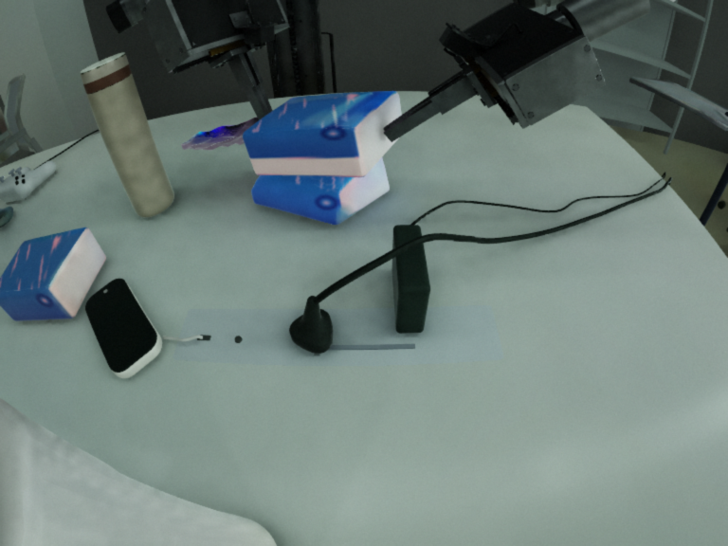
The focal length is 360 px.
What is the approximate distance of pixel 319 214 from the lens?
39.2 cm

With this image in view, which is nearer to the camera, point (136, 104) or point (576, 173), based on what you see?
point (136, 104)

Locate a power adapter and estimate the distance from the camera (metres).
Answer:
[406, 268], 0.272 metres

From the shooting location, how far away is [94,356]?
0.286 metres

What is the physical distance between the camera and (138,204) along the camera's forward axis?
0.413 metres

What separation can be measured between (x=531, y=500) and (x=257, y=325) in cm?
26.5

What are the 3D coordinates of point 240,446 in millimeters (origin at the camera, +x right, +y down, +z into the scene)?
(-92, 129, 237)

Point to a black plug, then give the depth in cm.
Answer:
[310, 325], 27.9 cm

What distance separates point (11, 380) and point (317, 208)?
41.7 centimetres

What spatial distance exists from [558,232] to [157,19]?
486 millimetres

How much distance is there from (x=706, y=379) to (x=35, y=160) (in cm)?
141.5

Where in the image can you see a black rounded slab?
(122, 332)

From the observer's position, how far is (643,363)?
0.262 metres

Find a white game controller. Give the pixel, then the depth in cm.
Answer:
(21,181), 50.5 cm

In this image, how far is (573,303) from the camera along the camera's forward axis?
1.034 ft

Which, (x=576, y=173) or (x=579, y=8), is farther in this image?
(x=576, y=173)

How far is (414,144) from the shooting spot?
0.533 m

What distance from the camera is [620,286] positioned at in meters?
0.326

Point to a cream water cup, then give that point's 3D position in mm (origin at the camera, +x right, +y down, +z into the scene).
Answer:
(154, 185), at (-274, -114, 408)

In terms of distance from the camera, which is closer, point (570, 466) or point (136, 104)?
point (570, 466)

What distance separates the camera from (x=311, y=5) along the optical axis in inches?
27.42

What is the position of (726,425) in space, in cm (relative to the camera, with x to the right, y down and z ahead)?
(35.2, 14.8, 20.0)
